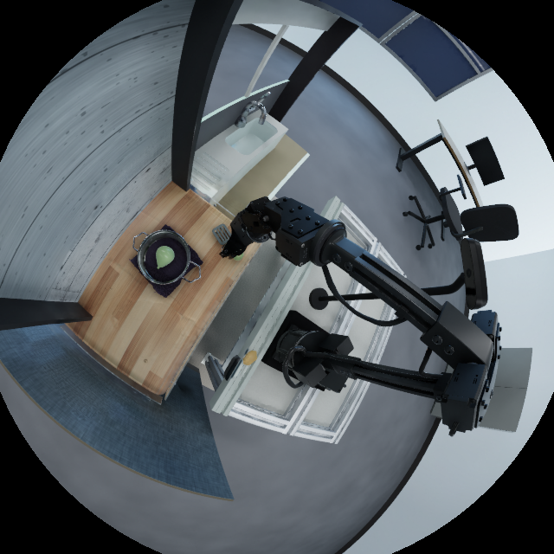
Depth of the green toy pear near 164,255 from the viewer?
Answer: 319 millimetres
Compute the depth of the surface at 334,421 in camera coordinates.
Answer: 527 millimetres
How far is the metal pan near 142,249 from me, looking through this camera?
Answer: 311 millimetres
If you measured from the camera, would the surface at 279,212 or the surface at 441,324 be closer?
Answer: The surface at 441,324
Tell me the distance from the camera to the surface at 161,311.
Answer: 343 millimetres
